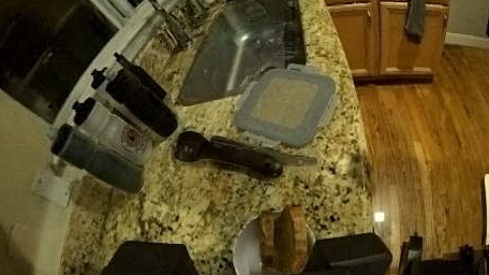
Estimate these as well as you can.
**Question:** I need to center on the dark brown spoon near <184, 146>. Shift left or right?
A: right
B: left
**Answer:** B

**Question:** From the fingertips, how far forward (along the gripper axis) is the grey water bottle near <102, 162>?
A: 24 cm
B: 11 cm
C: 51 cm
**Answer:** A

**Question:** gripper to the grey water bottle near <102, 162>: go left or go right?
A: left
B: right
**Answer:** A

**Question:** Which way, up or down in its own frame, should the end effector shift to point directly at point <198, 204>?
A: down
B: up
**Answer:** A

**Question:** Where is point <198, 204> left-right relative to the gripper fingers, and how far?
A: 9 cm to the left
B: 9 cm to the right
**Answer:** A

